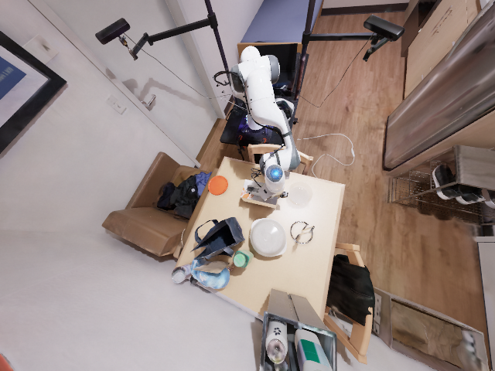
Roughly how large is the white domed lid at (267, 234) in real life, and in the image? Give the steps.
Real span ≈ 19.3 cm
Edges: (267, 219), (267, 256)
Span in pixels = 256 - 219 = 37 px
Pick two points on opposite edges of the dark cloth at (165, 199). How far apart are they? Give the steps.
Real span ≈ 28.5 cm
Edges: (165, 210), (167, 183)
Span in pixels = √((167 - 165)² + (210 - 183)²) = 27 px
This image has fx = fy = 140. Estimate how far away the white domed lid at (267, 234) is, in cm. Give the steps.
Depth = focal length · real span / span in pixels = 140 · 19.3 / 37 = 73.0 cm
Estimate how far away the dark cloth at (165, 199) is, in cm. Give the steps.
Depth = focal length · real span / span in pixels = 140 · 28.5 / 27 = 147.8 cm
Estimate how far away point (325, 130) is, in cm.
199.4
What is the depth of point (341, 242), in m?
1.502
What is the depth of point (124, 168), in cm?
120.5
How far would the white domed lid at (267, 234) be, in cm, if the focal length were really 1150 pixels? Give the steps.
Depth = focal length · real span / span in pixels = 1150 · 19.3 / 37 = 599.9 cm
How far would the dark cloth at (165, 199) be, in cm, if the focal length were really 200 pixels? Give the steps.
Depth = focal length · real span / span in pixels = 200 · 28.5 / 27 = 211.1 cm
